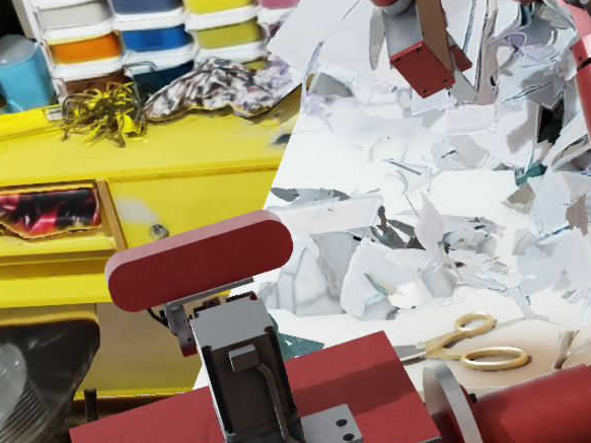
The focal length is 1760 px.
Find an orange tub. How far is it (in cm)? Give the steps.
Pixel: (109, 43)
Opposite edges: (79, 24), (86, 62)
Span in pixels = √((86 - 79)² + (62 - 24)²) = 39 px
Actual span ≈ 6.3 cm
Depth = focal length × actual span / span in pixels = 1760 × 6.3 / 39 = 284.3 cm
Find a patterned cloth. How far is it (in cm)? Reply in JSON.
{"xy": [272, 81], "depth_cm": 275.3}
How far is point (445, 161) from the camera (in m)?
2.231
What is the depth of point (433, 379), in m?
1.601
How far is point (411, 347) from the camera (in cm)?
191.3
